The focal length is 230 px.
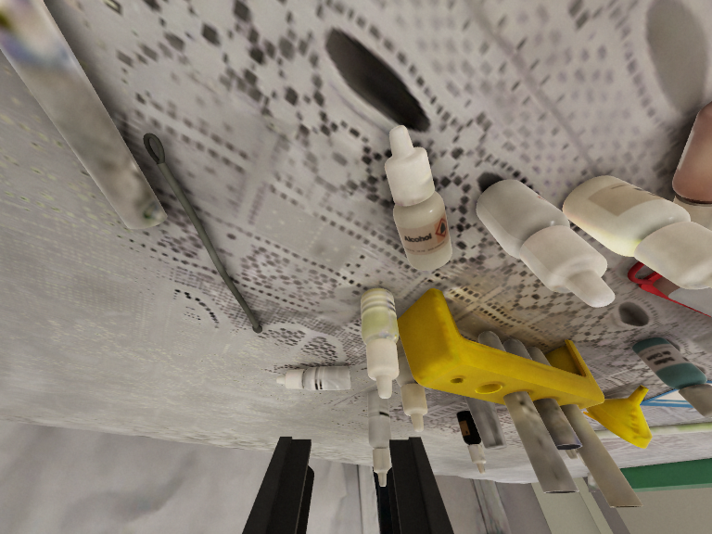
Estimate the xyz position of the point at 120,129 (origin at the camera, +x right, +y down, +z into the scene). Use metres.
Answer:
(-0.101, -0.059, 0.098)

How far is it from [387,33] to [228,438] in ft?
1.987

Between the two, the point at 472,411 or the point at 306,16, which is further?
the point at 472,411

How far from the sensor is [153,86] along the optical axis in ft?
0.290

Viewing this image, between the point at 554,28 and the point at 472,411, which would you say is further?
the point at 472,411

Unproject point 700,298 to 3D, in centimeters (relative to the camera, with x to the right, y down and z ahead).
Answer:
(22.1, 2.0, 14.7)

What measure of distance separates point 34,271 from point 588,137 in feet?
1.065

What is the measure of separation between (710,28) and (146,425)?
2.179 feet

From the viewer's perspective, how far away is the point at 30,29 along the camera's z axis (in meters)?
0.069

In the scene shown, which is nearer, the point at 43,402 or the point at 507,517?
the point at 43,402

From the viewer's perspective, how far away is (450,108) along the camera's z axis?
0.093 metres

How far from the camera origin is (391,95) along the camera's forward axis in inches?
3.53

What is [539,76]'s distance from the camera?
86mm

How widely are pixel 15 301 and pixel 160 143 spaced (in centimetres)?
20.5

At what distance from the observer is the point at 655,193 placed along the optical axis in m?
0.115

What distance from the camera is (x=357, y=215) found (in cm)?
12.5

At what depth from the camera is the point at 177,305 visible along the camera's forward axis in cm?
17.6
